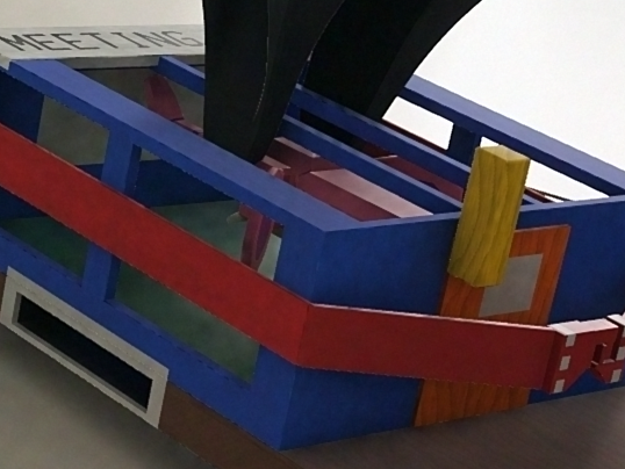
Question: How far does the camera sit from the spot at pixel (491, 80)?
Answer: 107.4 cm

Question: How far does the camera sit from the spot at pixel (113, 116)?
Answer: 61.0 cm

Question: How far does the camera sit from the spot at pixel (444, 421)?
Answer: 61.3 cm

Question: How far does the camera sit from the meeting room model at pixel (107, 238)?
Answer: 61.3 cm

Question: How far does the camera sit from the spot at pixel (500, 93)?
Answer: 105.6 cm

Question: How far does the camera sit from the spot at pixel (307, 340)?
Answer: 56.1 cm

Question: Estimate the camera's range to the spot at pixel (134, 217).
Answer: 60.4 cm

